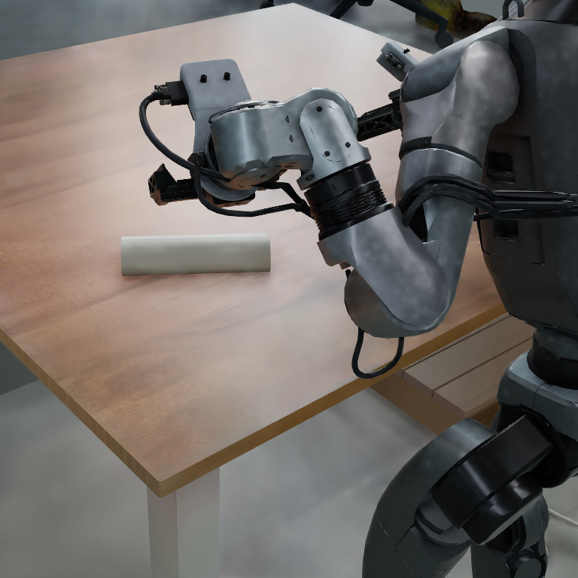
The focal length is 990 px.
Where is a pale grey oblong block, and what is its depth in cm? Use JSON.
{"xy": [222, 249], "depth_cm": 110.7}
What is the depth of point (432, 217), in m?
0.760
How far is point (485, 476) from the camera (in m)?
0.956
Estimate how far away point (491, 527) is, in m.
0.952
